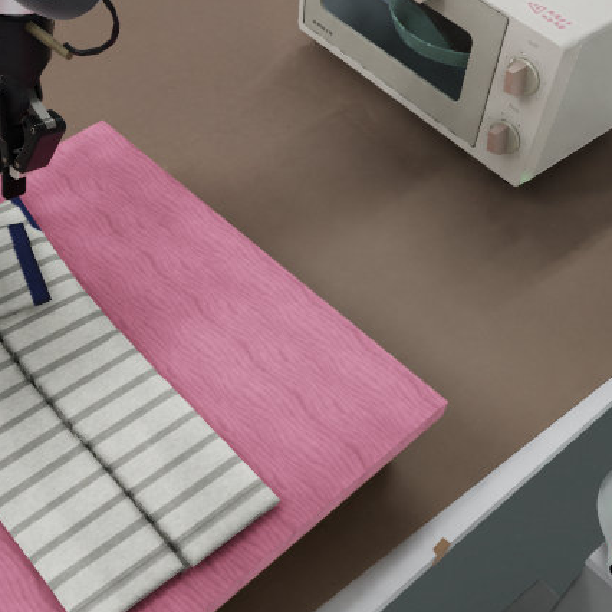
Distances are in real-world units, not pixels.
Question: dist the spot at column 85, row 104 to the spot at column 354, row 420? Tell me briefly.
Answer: Somewhere around 57.1 centimeters.

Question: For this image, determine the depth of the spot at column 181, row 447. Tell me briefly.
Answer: Around 67.2 centimeters.

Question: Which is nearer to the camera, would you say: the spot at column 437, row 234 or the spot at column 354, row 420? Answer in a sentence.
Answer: The spot at column 354, row 420 is the nearer one.

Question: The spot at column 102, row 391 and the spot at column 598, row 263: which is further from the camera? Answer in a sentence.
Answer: The spot at column 598, row 263 lies farther out.

